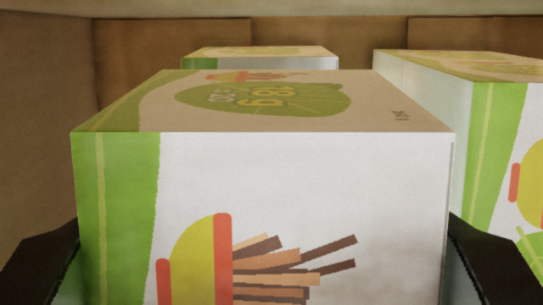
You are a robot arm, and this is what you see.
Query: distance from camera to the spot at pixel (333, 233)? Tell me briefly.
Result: Estimated at 0.112 metres.
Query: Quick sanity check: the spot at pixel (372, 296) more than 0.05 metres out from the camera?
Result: Yes.
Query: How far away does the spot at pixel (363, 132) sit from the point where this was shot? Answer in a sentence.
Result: The camera is 0.107 metres from the spot at pixel (363, 132).
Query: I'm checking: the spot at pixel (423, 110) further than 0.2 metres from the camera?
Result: No.
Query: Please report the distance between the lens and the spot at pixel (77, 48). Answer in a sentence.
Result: The spot at pixel (77, 48) sits about 0.323 metres away.
